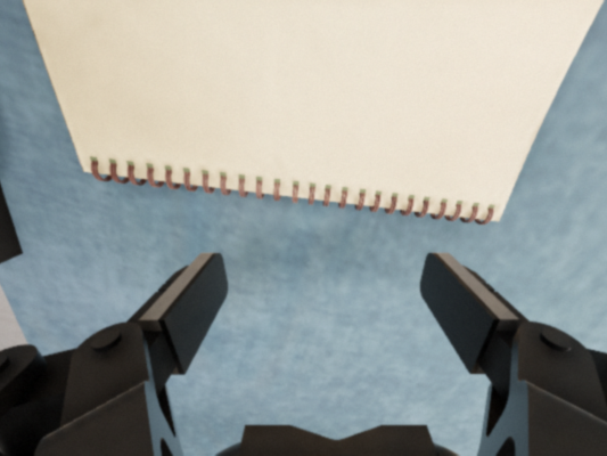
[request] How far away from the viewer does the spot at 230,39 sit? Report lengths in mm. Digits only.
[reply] 86
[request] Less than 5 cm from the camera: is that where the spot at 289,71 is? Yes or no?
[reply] No
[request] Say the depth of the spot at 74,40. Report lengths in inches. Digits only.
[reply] 3.6
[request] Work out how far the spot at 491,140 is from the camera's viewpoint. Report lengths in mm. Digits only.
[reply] 95
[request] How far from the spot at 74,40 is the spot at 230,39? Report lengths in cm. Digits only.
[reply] 5.9
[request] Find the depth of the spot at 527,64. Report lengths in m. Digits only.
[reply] 0.082
